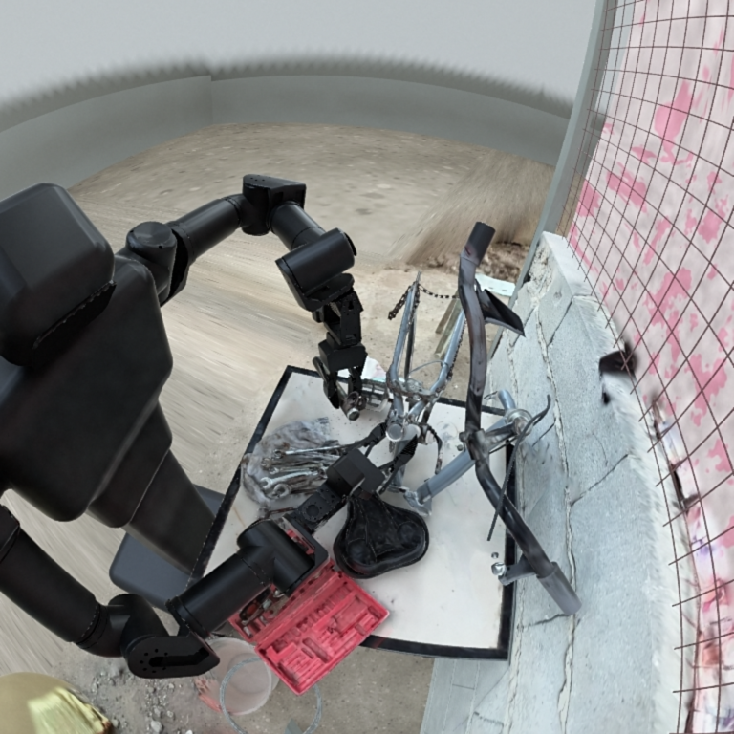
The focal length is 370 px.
distance from camera to the red tool case at (310, 635) = 0.540 m
distance camera to the seat post at (346, 405) = 0.751 m
distant one of the dirty cloth at (291, 430), the black saddle at (379, 536) = The dirty cloth
point (257, 706) distance from lens = 0.646 m
point (472, 411) distance to camera = 0.517 m
range the red tool case at (310, 635) to the dirty cloth at (291, 430) = 0.485 m
viewer distance to point (1, 269) = 0.181 m
point (288, 263) z distance from camera = 0.562 m
